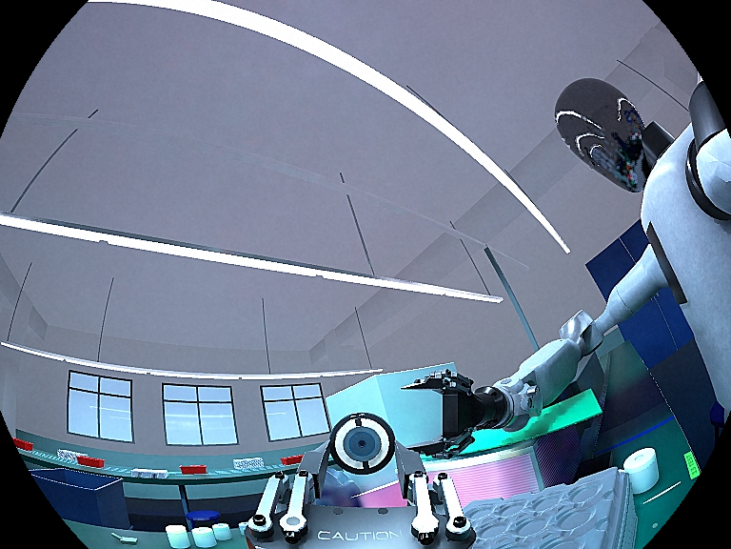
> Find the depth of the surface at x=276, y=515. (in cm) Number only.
7.8
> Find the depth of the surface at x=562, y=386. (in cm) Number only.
41.6
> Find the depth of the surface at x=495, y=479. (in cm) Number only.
36.2
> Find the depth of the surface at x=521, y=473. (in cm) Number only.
32.9
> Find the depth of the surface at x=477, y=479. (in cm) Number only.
39.0
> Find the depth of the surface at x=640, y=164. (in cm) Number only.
23.2
